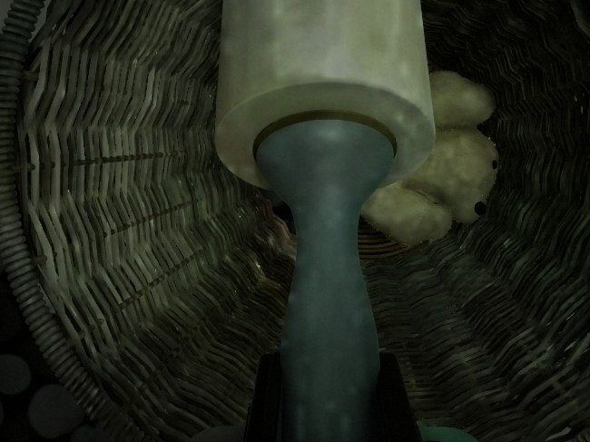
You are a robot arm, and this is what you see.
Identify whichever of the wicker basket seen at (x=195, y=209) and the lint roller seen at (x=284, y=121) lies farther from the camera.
wicker basket
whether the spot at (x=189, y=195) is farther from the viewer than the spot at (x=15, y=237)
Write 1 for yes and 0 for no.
1
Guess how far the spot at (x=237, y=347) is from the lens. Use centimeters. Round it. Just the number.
31
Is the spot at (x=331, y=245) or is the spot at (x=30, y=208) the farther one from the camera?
spot at (x=30, y=208)
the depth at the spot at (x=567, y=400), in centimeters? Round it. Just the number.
23
